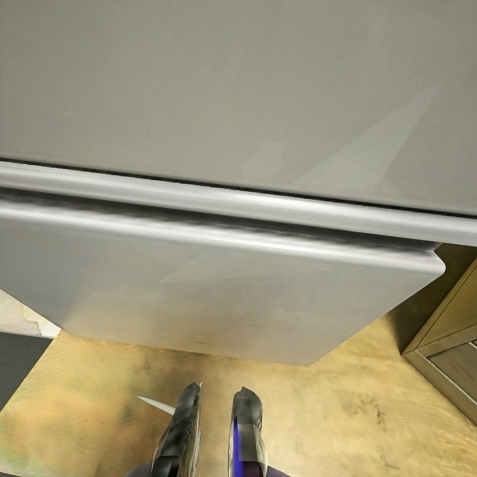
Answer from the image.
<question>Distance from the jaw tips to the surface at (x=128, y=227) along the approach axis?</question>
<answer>3.9 centimetres</answer>
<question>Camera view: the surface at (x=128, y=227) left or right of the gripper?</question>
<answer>left</answer>
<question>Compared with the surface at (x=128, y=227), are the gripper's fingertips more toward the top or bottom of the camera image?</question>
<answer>bottom</answer>
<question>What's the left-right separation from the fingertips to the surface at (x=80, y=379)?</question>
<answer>24.4 centimetres to the left</answer>
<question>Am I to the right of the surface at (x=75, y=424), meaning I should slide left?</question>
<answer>yes</answer>
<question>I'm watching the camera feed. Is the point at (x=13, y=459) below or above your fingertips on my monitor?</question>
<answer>below</answer>
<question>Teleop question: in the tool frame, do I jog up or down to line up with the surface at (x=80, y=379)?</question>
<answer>down</answer>
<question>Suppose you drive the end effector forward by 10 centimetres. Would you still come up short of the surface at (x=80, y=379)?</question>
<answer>yes</answer>
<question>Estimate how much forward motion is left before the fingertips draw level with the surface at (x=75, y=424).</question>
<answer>20.0 centimetres</answer>
